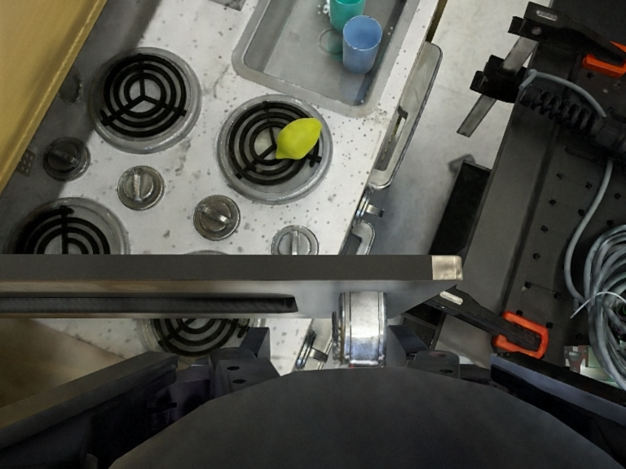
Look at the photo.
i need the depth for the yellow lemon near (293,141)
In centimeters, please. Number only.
57.7
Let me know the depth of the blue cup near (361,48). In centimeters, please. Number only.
72.9
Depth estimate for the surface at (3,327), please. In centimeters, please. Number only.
46.9
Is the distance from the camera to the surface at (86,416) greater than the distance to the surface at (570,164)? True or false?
False.
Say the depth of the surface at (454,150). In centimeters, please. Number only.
122.5
